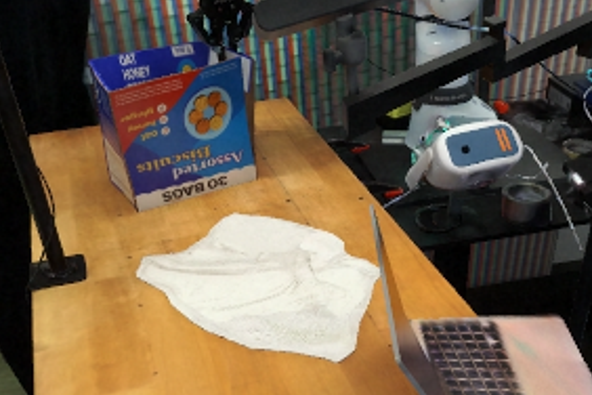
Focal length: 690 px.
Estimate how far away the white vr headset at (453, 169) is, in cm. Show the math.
Physical size: about 16.6 cm
Edges: (411, 149), (491, 187)
Apparent size = sqrt((491 - 411)^2 + (187 - 149)^2) = 89 px
Distance = focal length * physical size / apparent size = 690 * 16.6 / 89 = 128.7 cm
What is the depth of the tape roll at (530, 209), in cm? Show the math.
Physical size: about 9.3 cm
Edges: (501, 204), (551, 204)
Apparent size = 551 - 501 = 50 px
Distance = focal length * physical size / apparent size = 690 * 9.3 / 50 = 128.3 cm
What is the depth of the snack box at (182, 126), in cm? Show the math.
Physical size: about 28.5 cm
Edges: (169, 46), (195, 197)
Apparent size = sqrt((195 - 169)^2 + (197 - 46)^2) = 153 px
Distance = focal length * physical size / apparent size = 690 * 28.5 / 153 = 128.5 cm
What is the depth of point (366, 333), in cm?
96.2
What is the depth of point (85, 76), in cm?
165.1
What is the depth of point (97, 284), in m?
1.070
